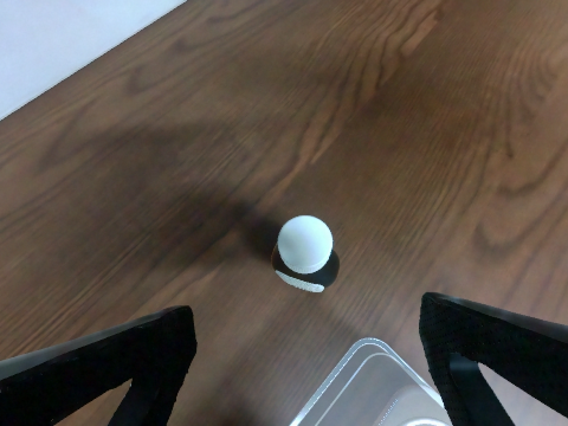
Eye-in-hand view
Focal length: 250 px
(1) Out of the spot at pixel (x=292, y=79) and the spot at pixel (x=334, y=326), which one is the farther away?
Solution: spot at pixel (x=292, y=79)
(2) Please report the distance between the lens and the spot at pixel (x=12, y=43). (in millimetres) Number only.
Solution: 314
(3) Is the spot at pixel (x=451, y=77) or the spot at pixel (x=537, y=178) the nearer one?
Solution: spot at pixel (x=537, y=178)
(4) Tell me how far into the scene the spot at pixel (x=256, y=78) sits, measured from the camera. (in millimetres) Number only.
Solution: 339
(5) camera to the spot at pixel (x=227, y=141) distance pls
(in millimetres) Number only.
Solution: 303
